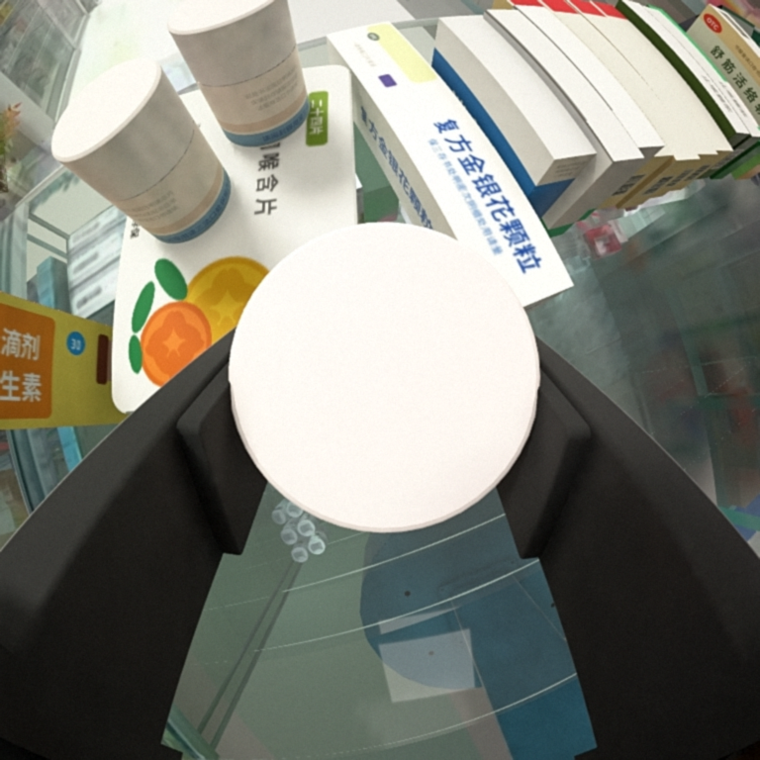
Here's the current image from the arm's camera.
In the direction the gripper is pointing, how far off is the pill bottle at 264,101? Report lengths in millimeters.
The pill bottle at 264,101: 67 mm.

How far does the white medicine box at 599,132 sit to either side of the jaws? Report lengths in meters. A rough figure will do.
Maybe 0.08 m right.

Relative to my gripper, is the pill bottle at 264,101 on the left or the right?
Looks like left.

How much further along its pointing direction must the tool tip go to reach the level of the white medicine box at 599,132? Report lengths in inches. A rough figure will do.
The white medicine box at 599,132: 2 in.

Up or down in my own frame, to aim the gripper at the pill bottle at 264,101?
Move the gripper up.

